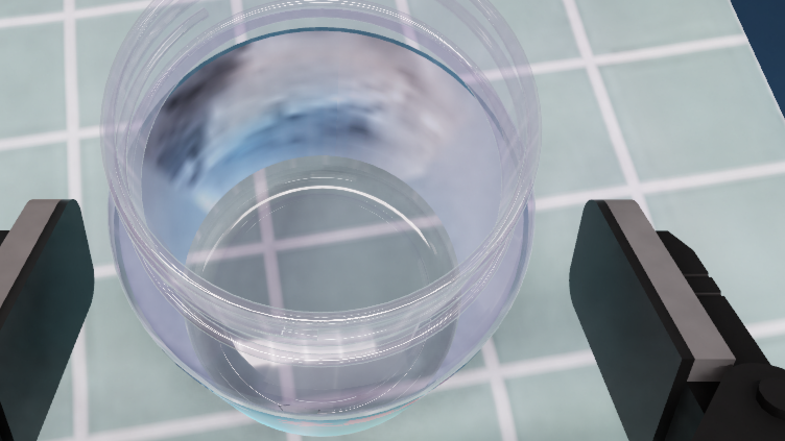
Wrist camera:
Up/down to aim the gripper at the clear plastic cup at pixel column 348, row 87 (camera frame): up
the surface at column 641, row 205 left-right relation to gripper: right
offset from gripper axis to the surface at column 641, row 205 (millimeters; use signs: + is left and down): -80, 30
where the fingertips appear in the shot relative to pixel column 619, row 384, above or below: above
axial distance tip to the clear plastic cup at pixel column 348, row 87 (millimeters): 25
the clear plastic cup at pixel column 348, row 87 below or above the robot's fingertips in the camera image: above
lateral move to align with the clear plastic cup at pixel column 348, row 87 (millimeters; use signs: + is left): -3
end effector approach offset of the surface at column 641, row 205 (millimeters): 47
